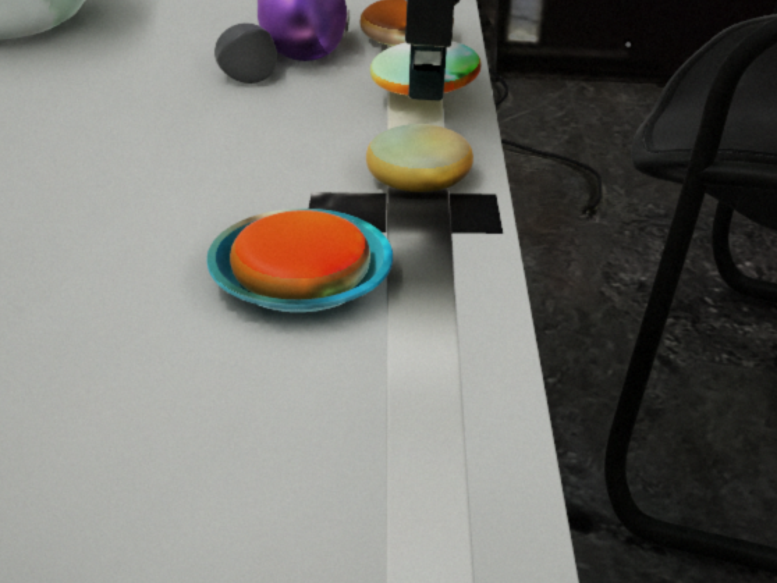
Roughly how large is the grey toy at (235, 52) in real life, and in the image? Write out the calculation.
Physical size: about 4.0 cm
Edge pixels: (214, 52), (276, 52)
Size in the image = 276 - 214 = 62 px
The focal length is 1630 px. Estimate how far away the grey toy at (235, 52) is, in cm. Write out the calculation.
Distance from the camera = focal length * physical size / size in the image = 1630 * 4.0 / 62 = 105.2 cm
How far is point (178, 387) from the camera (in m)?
0.75
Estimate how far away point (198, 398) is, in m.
0.74
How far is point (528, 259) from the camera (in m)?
2.47
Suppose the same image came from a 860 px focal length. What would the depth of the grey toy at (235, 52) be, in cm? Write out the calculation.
Distance from the camera = focal length * physical size / size in the image = 860 * 4.0 / 62 = 55.5 cm
